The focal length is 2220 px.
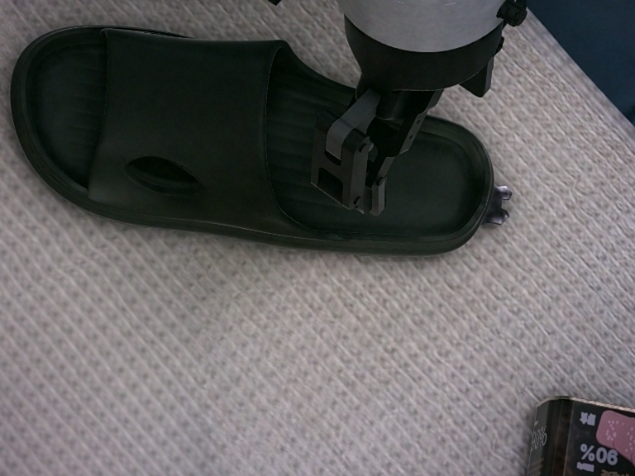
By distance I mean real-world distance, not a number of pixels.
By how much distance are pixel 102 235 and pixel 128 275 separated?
0.089 ft

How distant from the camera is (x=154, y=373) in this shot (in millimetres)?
1239

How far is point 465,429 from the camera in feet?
4.162

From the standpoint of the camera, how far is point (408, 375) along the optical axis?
4.164ft

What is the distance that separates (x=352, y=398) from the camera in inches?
49.55

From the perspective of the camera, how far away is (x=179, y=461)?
1229 mm

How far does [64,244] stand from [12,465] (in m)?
0.129

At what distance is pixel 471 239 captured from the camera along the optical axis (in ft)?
4.262

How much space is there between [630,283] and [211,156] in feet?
0.886

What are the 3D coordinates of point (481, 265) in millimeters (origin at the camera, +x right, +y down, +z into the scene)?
(96, 16, 1296)

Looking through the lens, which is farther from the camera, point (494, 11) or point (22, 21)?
point (22, 21)

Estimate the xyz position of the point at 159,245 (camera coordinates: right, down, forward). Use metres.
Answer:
(-0.090, 0.004, 1.258)

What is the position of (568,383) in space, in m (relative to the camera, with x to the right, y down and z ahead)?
(0.146, 0.084, 1.289)

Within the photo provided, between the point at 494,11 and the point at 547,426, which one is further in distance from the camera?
the point at 547,426

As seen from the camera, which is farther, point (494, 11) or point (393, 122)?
point (393, 122)

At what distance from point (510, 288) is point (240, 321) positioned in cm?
16.3

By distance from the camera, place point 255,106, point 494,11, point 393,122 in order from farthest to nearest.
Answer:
point 393,122, point 255,106, point 494,11

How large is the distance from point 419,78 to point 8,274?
0.321 metres

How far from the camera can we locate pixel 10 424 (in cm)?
121.3

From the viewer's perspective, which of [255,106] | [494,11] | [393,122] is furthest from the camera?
[393,122]

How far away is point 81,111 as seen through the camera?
125.7 cm

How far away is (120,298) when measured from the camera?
1.246m

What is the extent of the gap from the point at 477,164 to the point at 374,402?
0.152 meters
